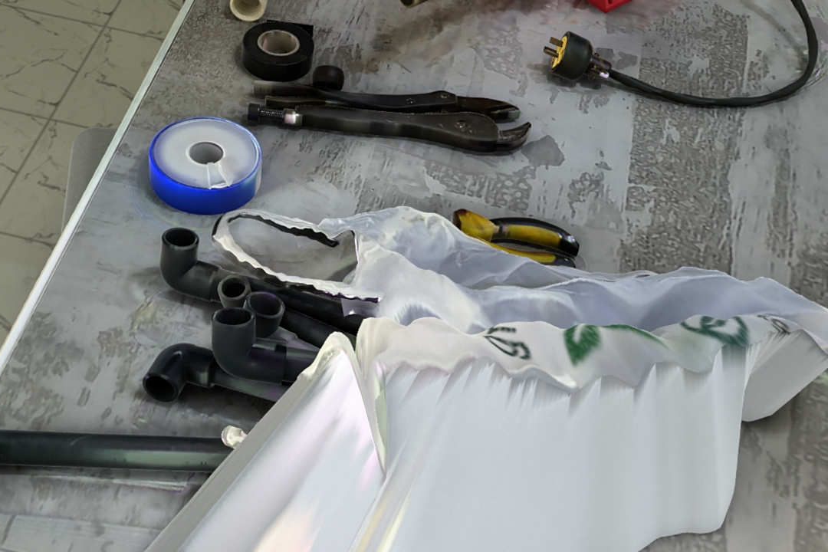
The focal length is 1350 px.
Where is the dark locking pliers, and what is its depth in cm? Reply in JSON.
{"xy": [395, 112], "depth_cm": 110.1}
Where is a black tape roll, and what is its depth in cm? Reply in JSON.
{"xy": [255, 46], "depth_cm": 113.0}
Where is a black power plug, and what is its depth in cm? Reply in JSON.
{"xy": [566, 60], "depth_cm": 114.3}
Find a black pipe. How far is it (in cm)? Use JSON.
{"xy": [277, 363], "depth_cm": 85.2}
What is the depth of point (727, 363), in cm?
81.1
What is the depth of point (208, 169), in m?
1.01
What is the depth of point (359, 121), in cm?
108.1
